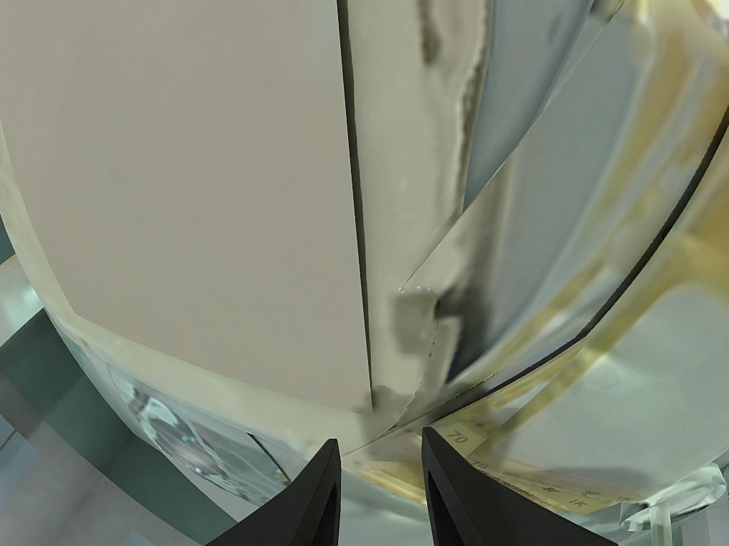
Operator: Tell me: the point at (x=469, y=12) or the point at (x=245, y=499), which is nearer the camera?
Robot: the point at (x=469, y=12)
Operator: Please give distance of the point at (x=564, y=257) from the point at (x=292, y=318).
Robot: 144 millimetres
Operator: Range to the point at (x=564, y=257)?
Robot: 129 millimetres
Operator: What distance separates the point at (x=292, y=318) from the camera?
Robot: 186 millimetres
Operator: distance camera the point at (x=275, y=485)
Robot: 473 millimetres
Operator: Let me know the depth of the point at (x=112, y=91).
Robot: 136 millimetres
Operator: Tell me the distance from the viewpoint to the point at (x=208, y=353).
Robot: 244 millimetres
